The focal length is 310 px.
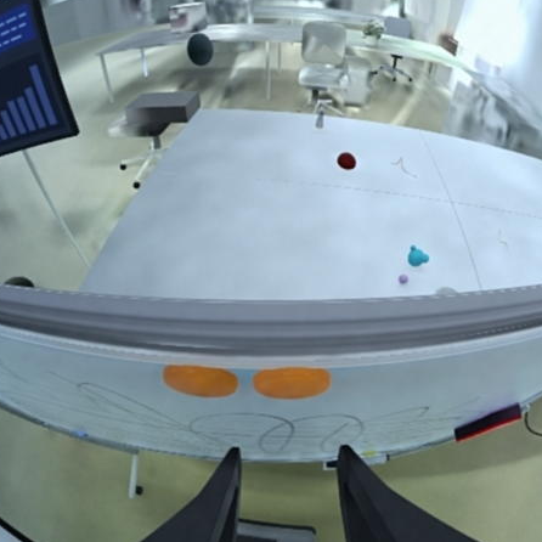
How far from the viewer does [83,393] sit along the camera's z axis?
171 millimetres

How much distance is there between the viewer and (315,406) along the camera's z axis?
0.15m

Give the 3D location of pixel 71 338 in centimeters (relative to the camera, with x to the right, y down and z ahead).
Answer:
(-6.3, 2.3, 8.5)

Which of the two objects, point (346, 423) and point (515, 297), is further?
point (346, 423)

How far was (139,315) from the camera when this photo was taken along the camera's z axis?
9.1 cm

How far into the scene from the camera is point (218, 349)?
0.276ft

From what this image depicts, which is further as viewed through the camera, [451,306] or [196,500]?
[451,306]

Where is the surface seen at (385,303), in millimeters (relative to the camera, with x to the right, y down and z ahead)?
(36, 11, 93)

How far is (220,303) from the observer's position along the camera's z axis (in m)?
0.09

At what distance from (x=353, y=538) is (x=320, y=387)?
0.06 metres

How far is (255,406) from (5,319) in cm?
12.2

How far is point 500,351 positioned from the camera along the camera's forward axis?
0.364ft

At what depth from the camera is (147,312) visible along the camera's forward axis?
0.301ft

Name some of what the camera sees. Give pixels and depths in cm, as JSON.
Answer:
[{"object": "orange magnet", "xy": [291, 389], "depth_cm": 10.1}, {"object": "red whiteboard eraser", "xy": [503, 413], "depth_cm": 26.6}]

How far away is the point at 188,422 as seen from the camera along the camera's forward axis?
0.21 m

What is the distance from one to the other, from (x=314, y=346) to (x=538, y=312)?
0.283ft

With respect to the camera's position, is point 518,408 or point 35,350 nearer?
point 35,350

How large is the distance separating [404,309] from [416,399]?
10.3 centimetres
